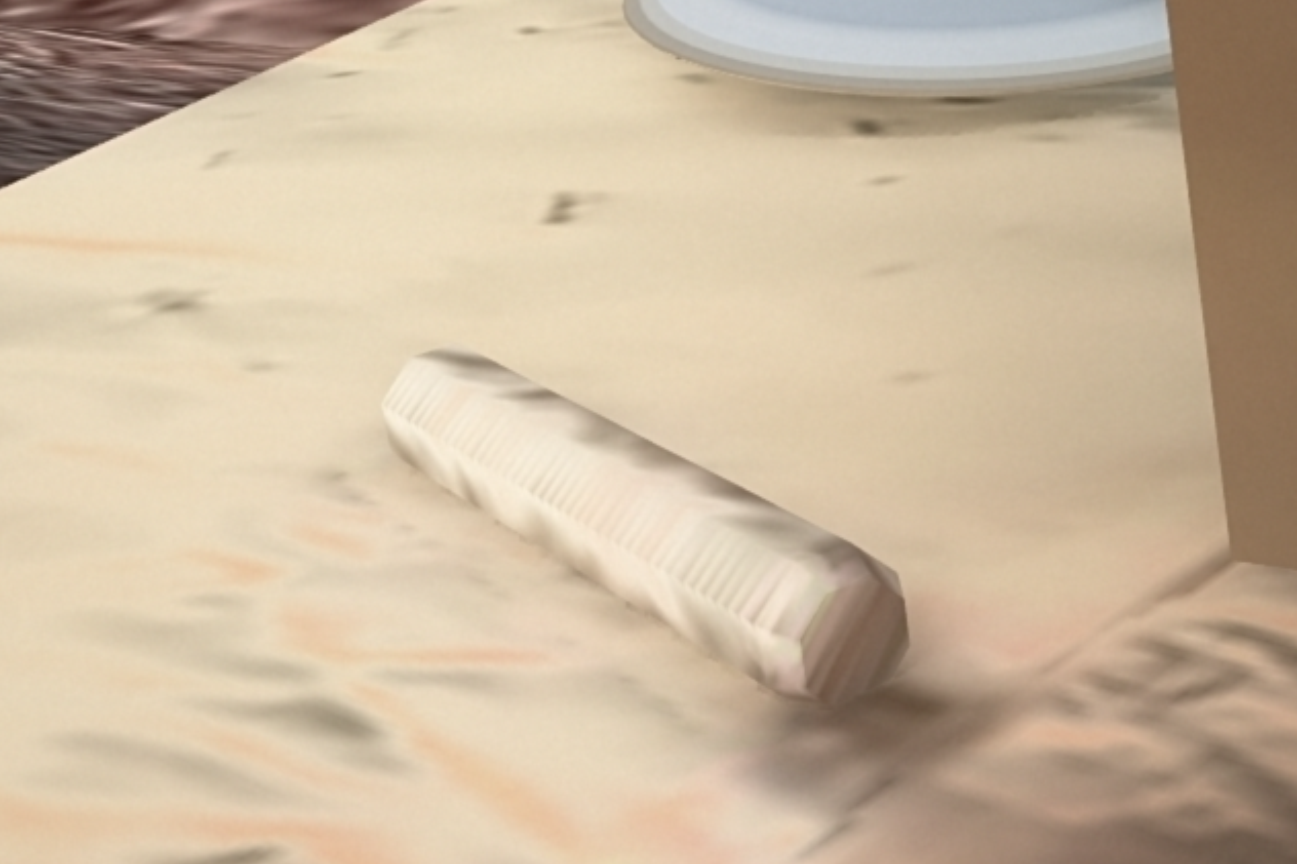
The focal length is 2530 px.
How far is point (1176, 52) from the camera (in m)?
0.17
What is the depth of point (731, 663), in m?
0.19
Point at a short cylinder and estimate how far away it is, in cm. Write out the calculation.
Position in the image: (834, 620)
Edge pixels: (607, 588), (685, 459)
Size in the image = sqrt((685 - 607)**2 + (588 - 459)**2) = 151 px
Real size ~ 1.2 cm
Depth = focal length * real size / size in the image = 2530 * 1.2 / 151 = 20.1 cm
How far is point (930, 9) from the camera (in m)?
0.33
